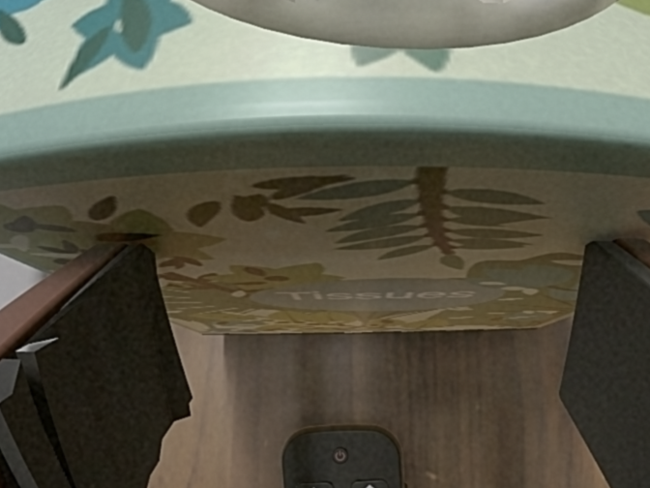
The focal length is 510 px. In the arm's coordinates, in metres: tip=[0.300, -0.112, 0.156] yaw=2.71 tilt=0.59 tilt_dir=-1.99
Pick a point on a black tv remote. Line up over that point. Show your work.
Black tv remote: pixel (323, 482)
Going straight down, the gripper lands at: (369, 361)
Error right in the image ≈ -0.016 m
Error up in the image ≈ -0.040 m
Image right, in the arm's axes = (cos(yaw), sin(yaw)) = (cos(2.71), sin(2.71)) = (-0.908, 0.418)
Image up, in the arm's axes = (-sin(yaw), cos(yaw)) = (-0.418, -0.908)
Move = error right * image right + error up * image up = -0.016 * (-0.908, 0.418) + (-0.040) * (-0.418, -0.908) = (0.031, 0.030) m
Target = tip + move = (0.300, -0.112) + (0.031, 0.030) = (0.331, -0.082) m
Length of the move = sqrt(0.031^2 + 0.030^2) = 0.043 m
Lined up before moving (within 0.02 m)? 0.043 >= 0.02, so no
